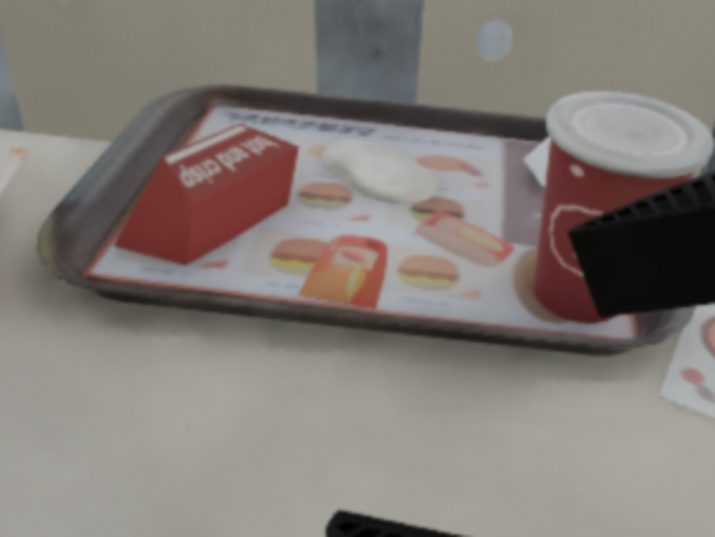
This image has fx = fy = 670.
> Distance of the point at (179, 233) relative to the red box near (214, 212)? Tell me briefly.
Straight line: 28 mm.
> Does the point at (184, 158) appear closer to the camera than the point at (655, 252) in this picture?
no
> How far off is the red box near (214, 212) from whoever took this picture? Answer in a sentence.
The camera is 472 mm from the red box near (214, 212).
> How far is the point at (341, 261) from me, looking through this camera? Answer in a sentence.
It's 463 mm away.
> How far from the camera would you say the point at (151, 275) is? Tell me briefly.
457 mm from the camera.
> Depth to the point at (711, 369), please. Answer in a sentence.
That's 395 mm.
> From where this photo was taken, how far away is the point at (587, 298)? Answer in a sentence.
It's about 408 mm away.
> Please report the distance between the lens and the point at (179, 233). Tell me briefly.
Maybe 464 mm.
